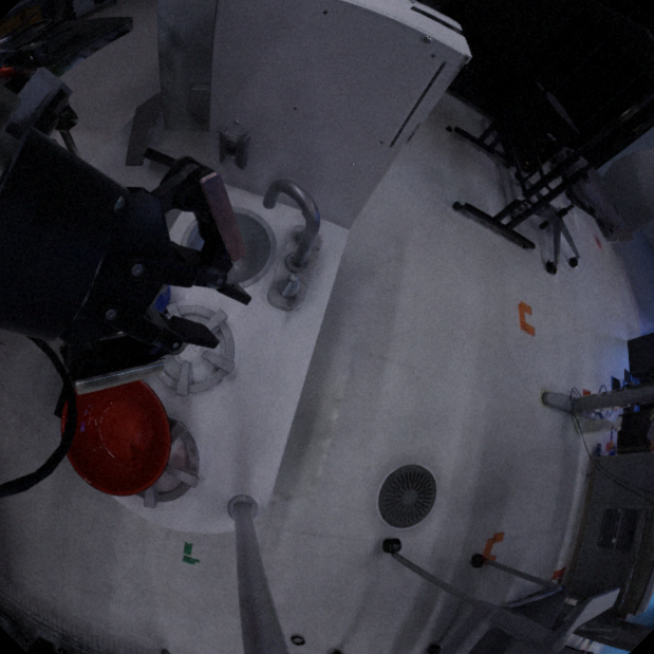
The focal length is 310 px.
Depth estimate for point (204, 103), please.
Answer: The camera sees point (204, 103) at a depth of 53.2cm.
Give the depth of the toy tap spout at (313, 210) relative to the camera.
Answer: By my estimate, the toy tap spout at (313, 210) is 36.7cm from the camera.
How far apart are the toy tap spout at (313, 210) and point (444, 56) in real space, point to point?
Answer: As the crow flies, the toy tap spout at (313, 210) to point (444, 56) is 25.0cm.
Judging by depth only, is point (89, 181) nearer to the viewer than point (444, 56)?
Answer: Yes.
Please compare point (132, 255) and point (266, 492) and say which is nearer to the camera.
Answer: Of point (132, 255) and point (266, 492), the lower depth value goes to point (132, 255).
